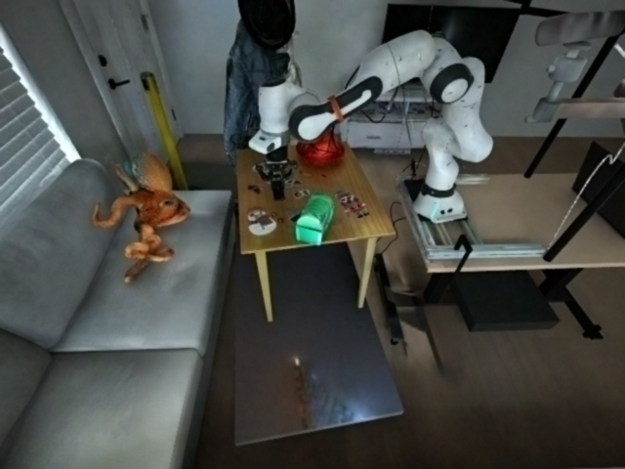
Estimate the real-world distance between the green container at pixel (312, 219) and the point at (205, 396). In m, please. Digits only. 1.07
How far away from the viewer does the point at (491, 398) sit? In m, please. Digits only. 1.56
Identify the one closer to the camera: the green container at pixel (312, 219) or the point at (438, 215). green container at pixel (312, 219)
